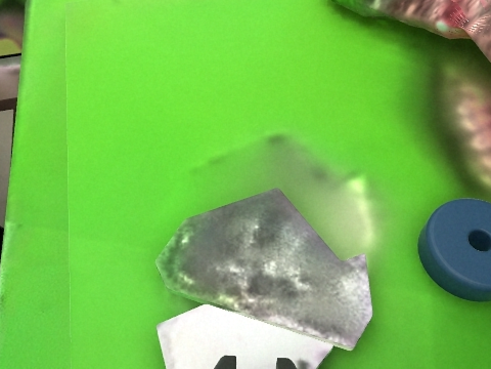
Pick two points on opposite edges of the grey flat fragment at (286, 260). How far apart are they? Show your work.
True size ≈ 6.3 cm
Edges: (180, 226), (370, 287)
Size in the image = √((370 − 180)² + (287 − 226)²) = 200 px
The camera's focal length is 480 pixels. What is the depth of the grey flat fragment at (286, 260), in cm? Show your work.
Depth = focal length × true size ÷ size in the image = 480 × 6.3 ÷ 200 = 15.1 cm
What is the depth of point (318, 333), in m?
0.14
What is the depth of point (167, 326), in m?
0.14
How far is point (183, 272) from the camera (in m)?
0.15
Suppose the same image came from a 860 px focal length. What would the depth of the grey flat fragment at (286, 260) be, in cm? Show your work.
Depth = focal length × true size ÷ size in the image = 860 × 6.3 ÷ 200 = 27.1 cm
